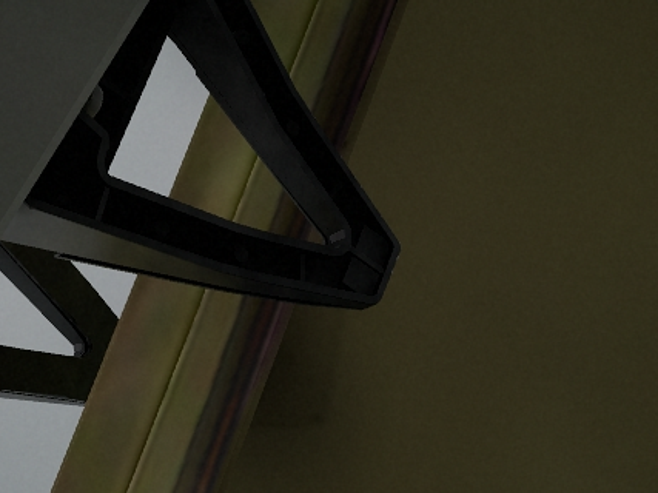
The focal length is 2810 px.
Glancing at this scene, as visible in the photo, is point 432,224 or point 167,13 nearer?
point 167,13

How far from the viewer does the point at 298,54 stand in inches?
21.39

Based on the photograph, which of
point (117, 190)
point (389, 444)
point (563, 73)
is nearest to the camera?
point (117, 190)

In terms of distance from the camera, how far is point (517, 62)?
52.3cm

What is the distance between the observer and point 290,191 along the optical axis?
0.488 metres

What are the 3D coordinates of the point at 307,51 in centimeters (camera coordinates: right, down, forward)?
(-0.4, -3.7, 54.0)

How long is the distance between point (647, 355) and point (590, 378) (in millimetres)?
14

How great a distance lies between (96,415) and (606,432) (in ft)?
0.327

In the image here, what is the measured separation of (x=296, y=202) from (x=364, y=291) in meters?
0.020

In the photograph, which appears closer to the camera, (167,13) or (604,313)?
(167,13)

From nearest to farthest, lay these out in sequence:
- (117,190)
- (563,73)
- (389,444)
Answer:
(117,190), (389,444), (563,73)

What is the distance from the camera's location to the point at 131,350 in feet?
1.785

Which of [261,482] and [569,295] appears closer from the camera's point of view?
[261,482]

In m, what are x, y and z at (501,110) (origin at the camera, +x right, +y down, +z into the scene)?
(0.032, -0.025, 0.519)

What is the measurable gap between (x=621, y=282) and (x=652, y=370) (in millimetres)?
17

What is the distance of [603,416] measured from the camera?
516 millimetres

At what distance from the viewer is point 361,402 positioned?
1.609 ft

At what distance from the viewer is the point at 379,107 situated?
1.659ft

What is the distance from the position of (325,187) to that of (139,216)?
0.132 ft

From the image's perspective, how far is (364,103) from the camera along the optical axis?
0.504m

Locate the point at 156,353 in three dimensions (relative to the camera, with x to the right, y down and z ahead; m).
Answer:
(-0.033, 0.020, 0.532)

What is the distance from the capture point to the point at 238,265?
47.7cm

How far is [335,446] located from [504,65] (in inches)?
3.26
